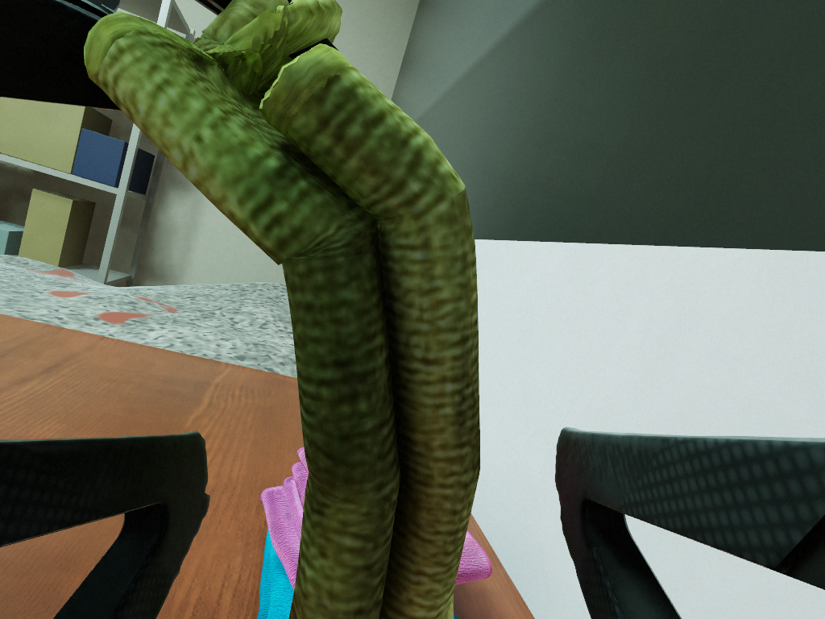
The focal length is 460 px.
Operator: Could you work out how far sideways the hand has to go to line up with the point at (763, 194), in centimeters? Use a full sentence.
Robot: Centering the tool tip on the point at (763, 194) calls for a sideways translation of 24.5 cm to the right.
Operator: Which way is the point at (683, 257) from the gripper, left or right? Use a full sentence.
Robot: Relative to the end effector, the point at (683, 257) falls on the right.
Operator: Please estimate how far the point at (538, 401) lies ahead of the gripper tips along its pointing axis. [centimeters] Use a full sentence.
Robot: Along where the gripper points, the separation between its tips and the point at (538, 401) is 38.8 cm.
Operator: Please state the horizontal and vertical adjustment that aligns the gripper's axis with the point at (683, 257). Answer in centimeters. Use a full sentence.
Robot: Move the gripper 21.7 cm to the right and 3.3 cm up.
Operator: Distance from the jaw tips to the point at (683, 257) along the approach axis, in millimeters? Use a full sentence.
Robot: The approach depth from the fingertips to the point at (683, 257) is about 277 mm.
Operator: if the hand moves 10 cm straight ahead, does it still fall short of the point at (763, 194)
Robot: Yes
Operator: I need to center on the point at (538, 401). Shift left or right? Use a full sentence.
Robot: For alignment with the point at (538, 401), the direction of travel is right.
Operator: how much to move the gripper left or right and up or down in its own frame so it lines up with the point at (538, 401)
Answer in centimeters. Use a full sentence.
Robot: The gripper should go 14.0 cm to the right and 12.2 cm down.
